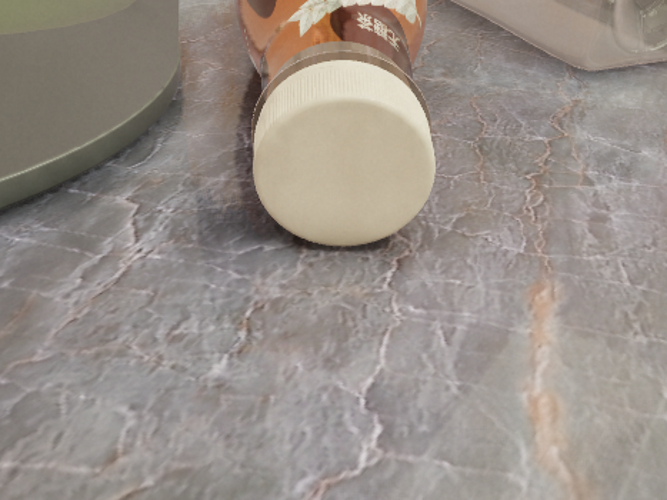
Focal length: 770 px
<question>I'd like the distance from the camera to the spot at (253, 366).
A) 5.4 inches
B) 2.7 inches</question>
<answer>A)</answer>
<question>Depth-wise, how much farther is the spot at (352, 87) than the spot at (269, 436)?</question>
<answer>1.0 inches</answer>
<question>Is the spot at (513, 166) nearer to the camera than the spot at (287, 393), or the other way round?
A) the spot at (513, 166)
B) the spot at (287, 393)</question>
<answer>B)</answer>
<question>is the camera less than 10 inches away from the spot at (329, 372)
A) No
B) Yes</question>
<answer>B)</answer>
<question>Give the depth of the spot at (343, 147) relative to the camera.
A) 11.9 inches
B) 6.0 inches
C) 3.0 inches</question>
<answer>B)</answer>
